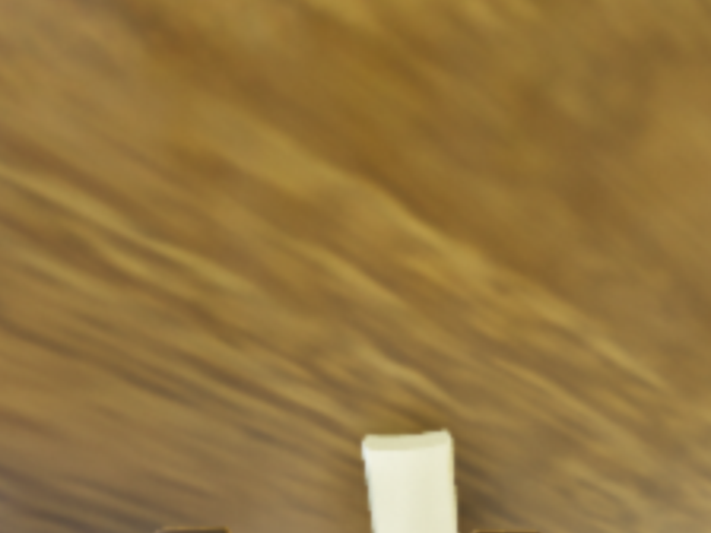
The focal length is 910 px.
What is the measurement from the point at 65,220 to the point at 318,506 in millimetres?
50

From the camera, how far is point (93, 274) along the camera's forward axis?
0.313ft

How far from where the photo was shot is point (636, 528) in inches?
4.75

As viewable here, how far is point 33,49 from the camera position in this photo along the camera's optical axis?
0.266 feet

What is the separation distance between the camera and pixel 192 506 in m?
0.118

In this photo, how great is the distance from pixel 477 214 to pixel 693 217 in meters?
0.022

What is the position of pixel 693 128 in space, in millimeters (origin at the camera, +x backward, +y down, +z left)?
(-84, -13, -31)

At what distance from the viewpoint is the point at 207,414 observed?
0.354 ft

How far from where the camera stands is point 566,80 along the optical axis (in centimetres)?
8.1

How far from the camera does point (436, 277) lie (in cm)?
9.5

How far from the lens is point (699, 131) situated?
8.4 cm

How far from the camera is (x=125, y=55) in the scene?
3.19 inches

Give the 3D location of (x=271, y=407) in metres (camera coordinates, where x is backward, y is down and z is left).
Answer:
(-0.107, 0.017, 0.010)

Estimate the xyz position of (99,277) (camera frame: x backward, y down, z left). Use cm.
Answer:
(-9.6, 0.1, 2.6)
